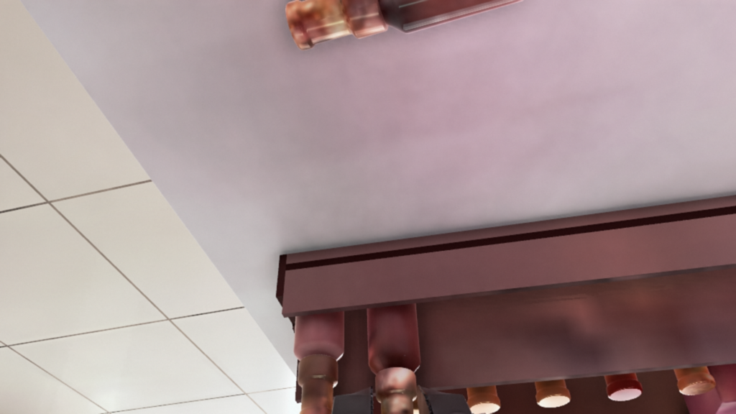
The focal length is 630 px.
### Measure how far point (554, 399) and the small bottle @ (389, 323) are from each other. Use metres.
0.07 m

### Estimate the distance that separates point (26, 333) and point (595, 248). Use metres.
1.98 m

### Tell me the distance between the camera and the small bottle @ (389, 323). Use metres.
0.23 m

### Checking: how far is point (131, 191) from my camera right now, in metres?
1.37 m

